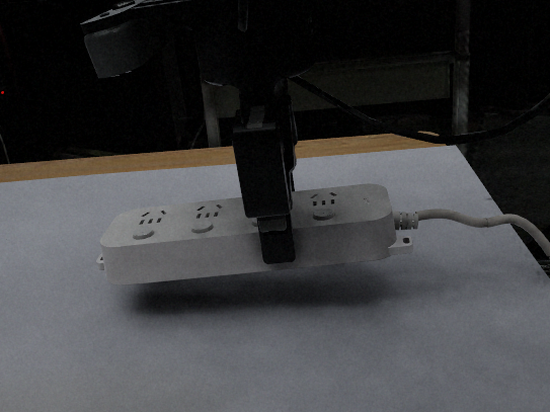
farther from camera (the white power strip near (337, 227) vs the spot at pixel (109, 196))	the spot at pixel (109, 196)
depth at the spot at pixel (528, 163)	88.9 in
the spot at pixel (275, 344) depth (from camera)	18.2 in
